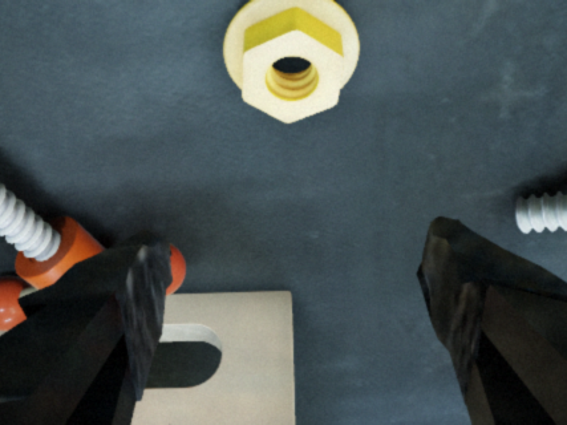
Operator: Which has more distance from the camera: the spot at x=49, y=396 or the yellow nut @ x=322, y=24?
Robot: yellow nut @ x=322, y=24
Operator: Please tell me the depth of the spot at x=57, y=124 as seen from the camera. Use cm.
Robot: 17.1
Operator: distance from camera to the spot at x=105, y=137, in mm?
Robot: 174
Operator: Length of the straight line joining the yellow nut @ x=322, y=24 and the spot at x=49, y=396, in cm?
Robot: 10.4
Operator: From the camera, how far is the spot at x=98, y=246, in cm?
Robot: 19.9
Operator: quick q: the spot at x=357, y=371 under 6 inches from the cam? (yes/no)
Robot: no
